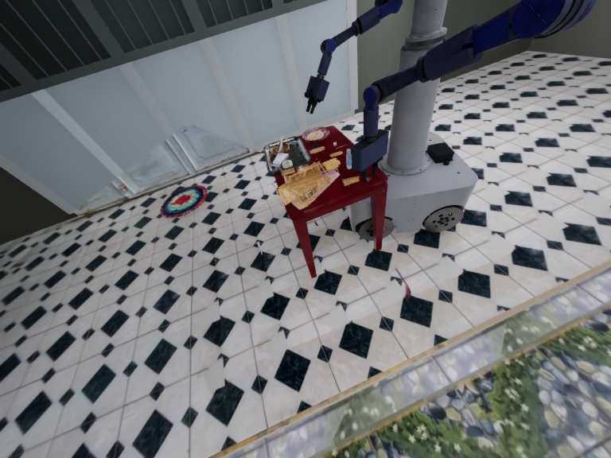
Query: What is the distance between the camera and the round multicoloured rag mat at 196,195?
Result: About 76.4 inches
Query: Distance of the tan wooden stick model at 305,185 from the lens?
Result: About 35.2 inches
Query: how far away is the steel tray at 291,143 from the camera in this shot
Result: About 46.9 inches
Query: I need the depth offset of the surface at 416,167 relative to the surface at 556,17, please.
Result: About 29.8 inches
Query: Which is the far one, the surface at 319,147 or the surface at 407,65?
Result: The surface at 319,147
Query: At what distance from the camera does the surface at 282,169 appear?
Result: About 39.5 inches
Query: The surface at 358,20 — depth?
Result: About 39.6 inches
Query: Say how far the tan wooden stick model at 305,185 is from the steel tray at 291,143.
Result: About 16.8 inches
